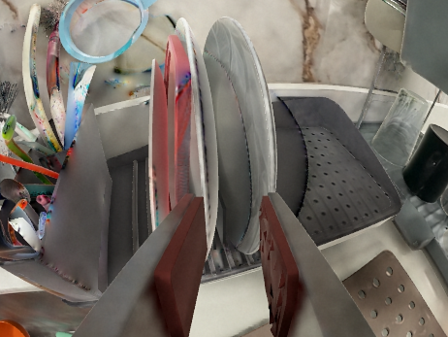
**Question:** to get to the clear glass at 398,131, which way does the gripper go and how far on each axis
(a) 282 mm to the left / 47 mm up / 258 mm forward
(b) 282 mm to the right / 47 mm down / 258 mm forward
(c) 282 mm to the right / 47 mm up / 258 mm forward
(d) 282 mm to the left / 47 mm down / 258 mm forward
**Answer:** c

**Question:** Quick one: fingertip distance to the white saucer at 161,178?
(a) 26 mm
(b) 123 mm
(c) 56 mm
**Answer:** c

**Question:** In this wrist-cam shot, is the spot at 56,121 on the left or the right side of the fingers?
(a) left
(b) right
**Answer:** a

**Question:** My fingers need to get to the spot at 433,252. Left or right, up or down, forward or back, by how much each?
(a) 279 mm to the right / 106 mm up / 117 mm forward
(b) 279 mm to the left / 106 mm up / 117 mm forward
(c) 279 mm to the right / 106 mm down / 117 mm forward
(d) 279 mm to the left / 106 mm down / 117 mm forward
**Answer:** c

